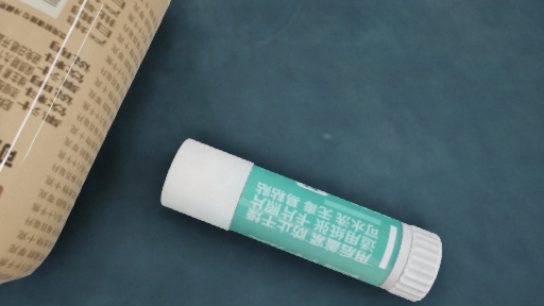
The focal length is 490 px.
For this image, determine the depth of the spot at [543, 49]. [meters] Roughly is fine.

0.22 meters

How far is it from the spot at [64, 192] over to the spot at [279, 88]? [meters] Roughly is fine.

0.09 meters

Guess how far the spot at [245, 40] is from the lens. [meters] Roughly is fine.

0.21 meters

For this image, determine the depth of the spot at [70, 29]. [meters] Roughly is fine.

0.14 meters

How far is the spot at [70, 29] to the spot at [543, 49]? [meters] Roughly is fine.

0.20 meters

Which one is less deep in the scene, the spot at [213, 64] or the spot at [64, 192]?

the spot at [64, 192]

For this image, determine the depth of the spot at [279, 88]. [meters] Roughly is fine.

0.20 meters

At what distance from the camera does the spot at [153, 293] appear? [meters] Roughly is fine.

0.17 meters

